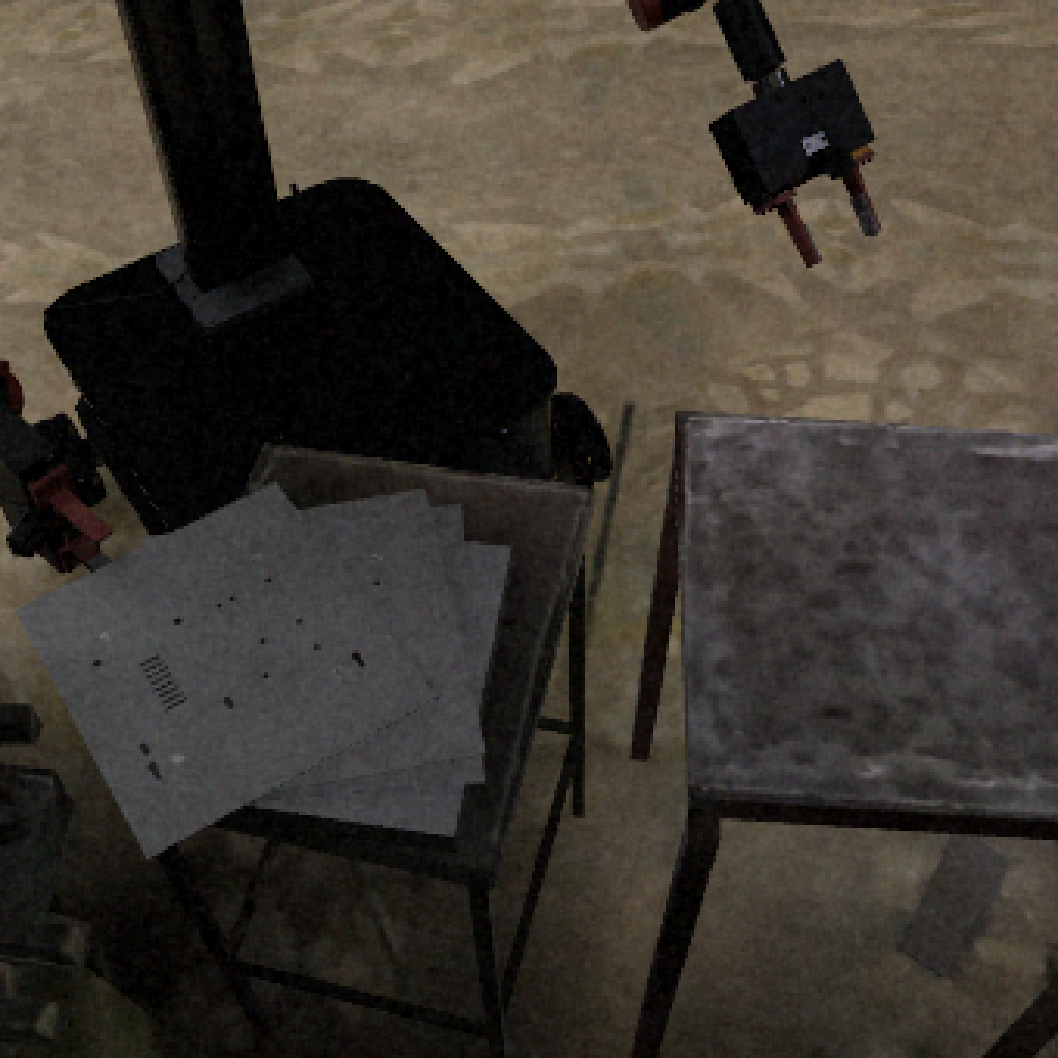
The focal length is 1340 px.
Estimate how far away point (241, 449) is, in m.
1.721
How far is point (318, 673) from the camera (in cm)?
110.0
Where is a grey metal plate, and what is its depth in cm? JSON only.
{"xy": [306, 664], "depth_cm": 110.7}
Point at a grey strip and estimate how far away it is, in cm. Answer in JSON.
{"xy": [938, 916], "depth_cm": 158.2}
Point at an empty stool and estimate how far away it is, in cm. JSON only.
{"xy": [1037, 558], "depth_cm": 113.2}
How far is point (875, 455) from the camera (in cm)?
121.6
